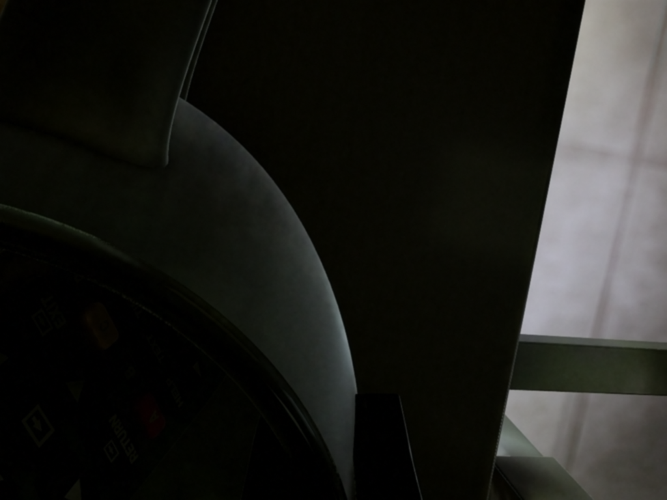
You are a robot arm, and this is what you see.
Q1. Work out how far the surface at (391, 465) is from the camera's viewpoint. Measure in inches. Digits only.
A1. 3.3

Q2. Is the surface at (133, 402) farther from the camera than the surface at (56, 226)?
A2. Yes.

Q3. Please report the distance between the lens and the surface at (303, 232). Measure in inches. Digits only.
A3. 4.5

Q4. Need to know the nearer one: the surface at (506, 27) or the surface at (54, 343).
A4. surface at (54, 343)

